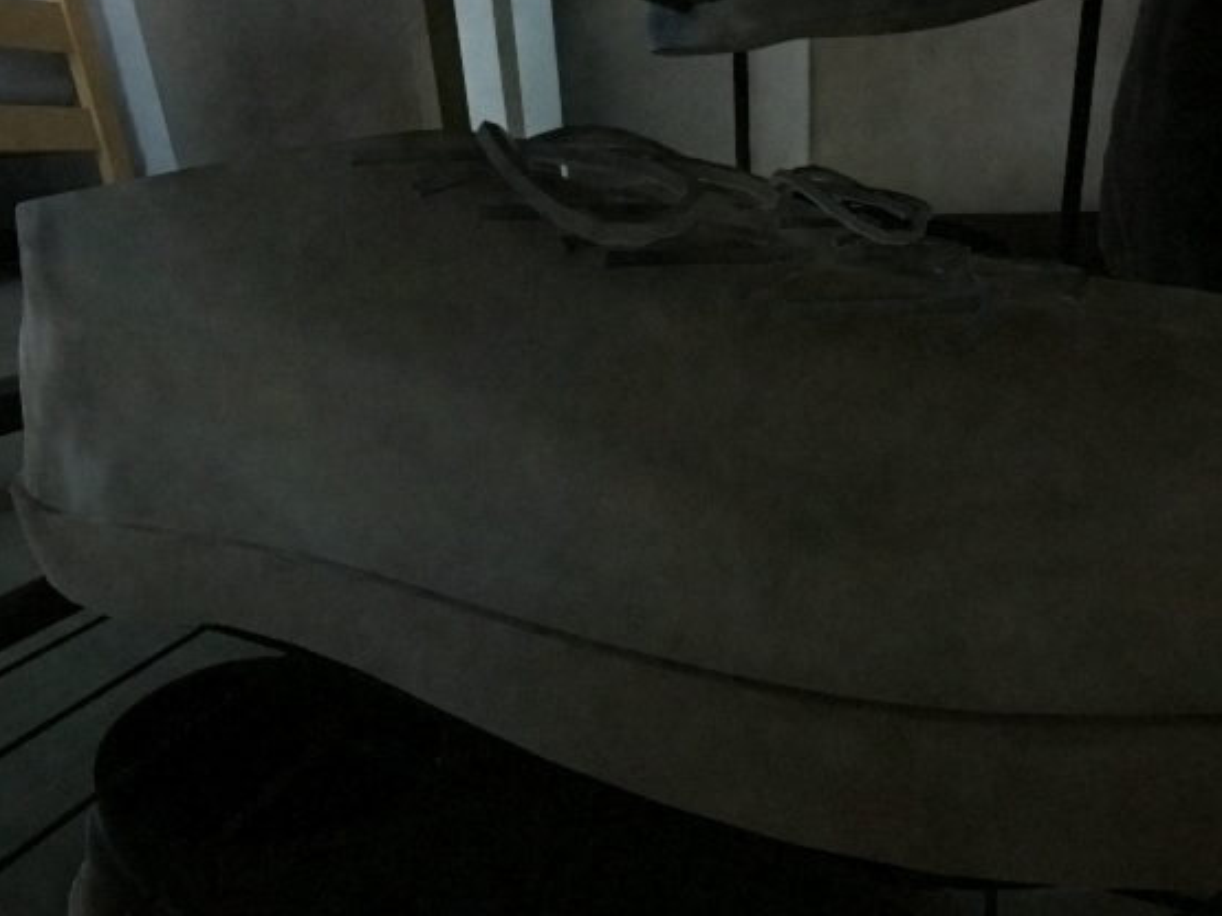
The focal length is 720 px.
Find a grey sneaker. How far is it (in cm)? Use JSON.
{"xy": [705, 549], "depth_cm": 8.2}
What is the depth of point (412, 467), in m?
0.102
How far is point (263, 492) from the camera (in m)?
0.120
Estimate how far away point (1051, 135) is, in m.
1.106
